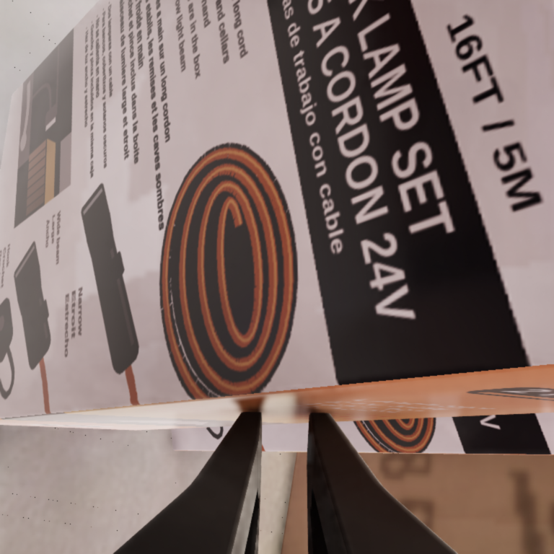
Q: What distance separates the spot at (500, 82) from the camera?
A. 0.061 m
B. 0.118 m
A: A. 0.061 m
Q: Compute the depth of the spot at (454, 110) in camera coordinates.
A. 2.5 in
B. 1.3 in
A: A. 2.5 in
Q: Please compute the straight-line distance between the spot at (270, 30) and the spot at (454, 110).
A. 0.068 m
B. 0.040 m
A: B. 0.040 m
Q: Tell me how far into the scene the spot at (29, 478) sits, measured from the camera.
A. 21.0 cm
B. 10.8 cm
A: A. 21.0 cm
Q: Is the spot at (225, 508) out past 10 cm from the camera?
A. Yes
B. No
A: B. No
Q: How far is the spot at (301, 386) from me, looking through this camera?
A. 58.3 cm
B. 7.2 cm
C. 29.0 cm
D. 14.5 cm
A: B. 7.2 cm
